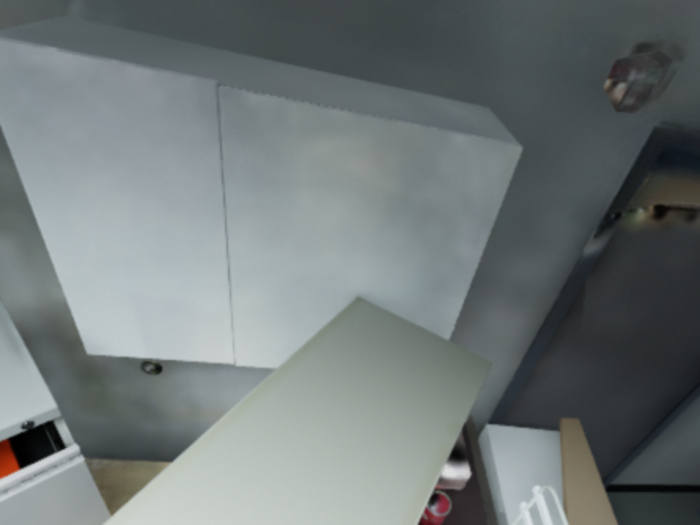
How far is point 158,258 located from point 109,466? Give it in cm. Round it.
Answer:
85
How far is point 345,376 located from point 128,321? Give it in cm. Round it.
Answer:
63
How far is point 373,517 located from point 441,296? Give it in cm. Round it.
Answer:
60
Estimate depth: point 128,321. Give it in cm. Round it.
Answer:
116
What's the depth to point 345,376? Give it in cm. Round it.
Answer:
86
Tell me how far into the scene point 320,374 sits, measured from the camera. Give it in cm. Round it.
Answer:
85
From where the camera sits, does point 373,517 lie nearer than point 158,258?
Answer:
Yes.
